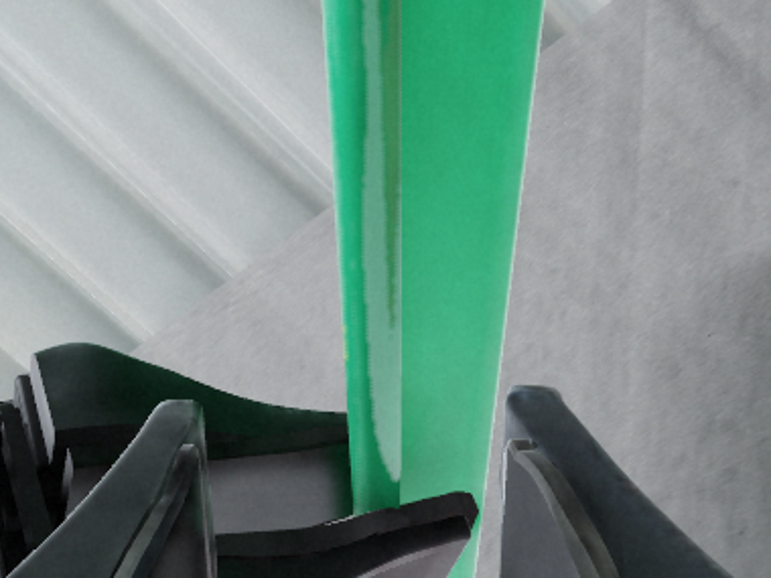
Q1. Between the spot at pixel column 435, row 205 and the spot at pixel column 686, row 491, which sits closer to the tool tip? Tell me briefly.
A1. The spot at pixel column 435, row 205.

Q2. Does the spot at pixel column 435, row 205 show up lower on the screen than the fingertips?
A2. No.

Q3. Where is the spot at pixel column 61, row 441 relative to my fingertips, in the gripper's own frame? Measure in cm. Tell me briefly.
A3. You'd move 4.6 cm left, 3.3 cm down and 4.9 cm forward.

